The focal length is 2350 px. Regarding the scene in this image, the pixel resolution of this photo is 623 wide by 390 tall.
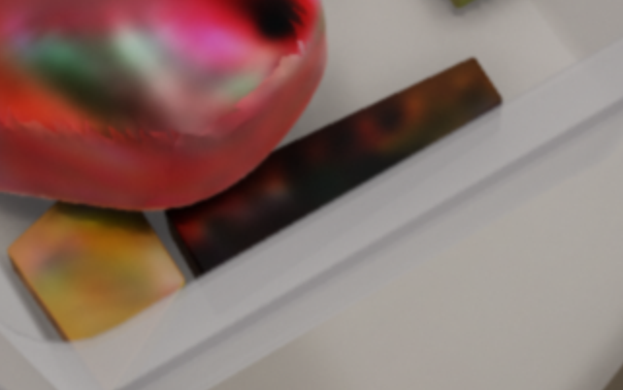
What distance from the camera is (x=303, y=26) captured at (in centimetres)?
53.2

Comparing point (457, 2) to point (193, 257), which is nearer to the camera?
point (193, 257)

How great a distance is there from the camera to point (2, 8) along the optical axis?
561 mm

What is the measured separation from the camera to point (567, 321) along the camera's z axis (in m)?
0.57

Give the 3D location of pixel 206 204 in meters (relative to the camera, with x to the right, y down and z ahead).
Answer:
(-0.025, 0.002, 0.566)

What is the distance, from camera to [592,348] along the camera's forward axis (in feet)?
1.87

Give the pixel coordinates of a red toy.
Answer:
(98, 28)

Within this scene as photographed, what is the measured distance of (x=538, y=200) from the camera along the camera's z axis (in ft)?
1.92

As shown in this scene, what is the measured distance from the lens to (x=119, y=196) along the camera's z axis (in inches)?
21.62

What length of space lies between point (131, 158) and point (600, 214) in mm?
124

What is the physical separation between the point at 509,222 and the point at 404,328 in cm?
3.8

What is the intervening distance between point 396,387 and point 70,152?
97mm

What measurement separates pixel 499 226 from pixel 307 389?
2.50 inches

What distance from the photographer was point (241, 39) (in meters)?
0.52

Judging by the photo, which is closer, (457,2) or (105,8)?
(105,8)

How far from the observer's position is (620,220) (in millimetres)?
582

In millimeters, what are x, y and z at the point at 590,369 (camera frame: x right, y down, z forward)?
(67, 42, 567)
